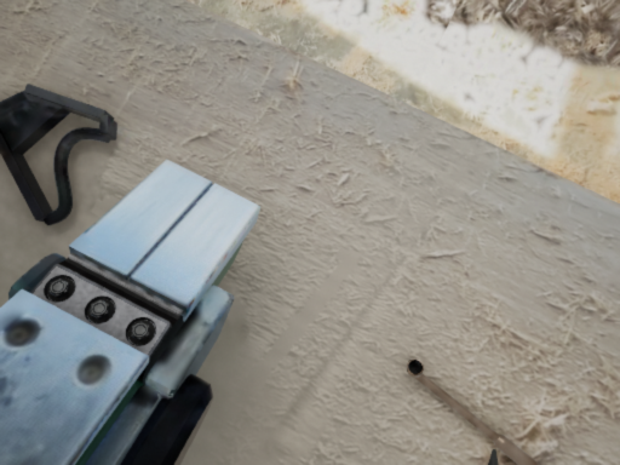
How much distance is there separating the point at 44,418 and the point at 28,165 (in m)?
0.247

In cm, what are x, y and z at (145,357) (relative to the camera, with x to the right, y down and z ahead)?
(-8.0, 6.1, 20.0)

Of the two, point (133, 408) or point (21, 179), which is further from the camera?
point (21, 179)

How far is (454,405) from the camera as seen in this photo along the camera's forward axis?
328 millimetres

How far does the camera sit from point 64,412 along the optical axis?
0.176 metres

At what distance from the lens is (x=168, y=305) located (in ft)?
0.733

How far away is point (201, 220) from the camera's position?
0.856 ft

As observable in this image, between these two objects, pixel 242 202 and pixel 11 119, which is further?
pixel 11 119

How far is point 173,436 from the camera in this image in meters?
0.198

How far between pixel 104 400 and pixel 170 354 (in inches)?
1.48

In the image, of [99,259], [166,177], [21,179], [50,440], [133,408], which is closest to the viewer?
[50,440]

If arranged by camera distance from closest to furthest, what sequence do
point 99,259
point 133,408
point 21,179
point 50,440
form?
point 50,440
point 133,408
point 99,259
point 21,179

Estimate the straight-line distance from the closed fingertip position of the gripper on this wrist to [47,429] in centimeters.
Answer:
13.4

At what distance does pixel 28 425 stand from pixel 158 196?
140 mm

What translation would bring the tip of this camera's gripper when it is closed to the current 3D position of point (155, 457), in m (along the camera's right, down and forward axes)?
(-0.067, 0.046, 0.103)

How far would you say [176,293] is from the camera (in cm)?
22.5

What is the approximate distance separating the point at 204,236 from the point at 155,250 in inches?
1.16

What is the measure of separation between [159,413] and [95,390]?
0.112 feet

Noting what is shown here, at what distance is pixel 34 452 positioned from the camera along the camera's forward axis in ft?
0.542

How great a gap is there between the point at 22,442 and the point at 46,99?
0.271 metres

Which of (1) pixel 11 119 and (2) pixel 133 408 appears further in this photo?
(1) pixel 11 119

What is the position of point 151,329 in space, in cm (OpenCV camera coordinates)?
(-8.2, 5.1, 21.4)

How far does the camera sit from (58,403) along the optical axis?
0.178 m

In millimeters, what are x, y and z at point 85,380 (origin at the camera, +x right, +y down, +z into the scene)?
(-102, 67, 186)

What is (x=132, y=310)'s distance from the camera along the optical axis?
8.44 inches

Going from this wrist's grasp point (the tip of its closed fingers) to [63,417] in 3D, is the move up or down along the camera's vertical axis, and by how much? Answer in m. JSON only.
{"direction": "down", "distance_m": 0.020}
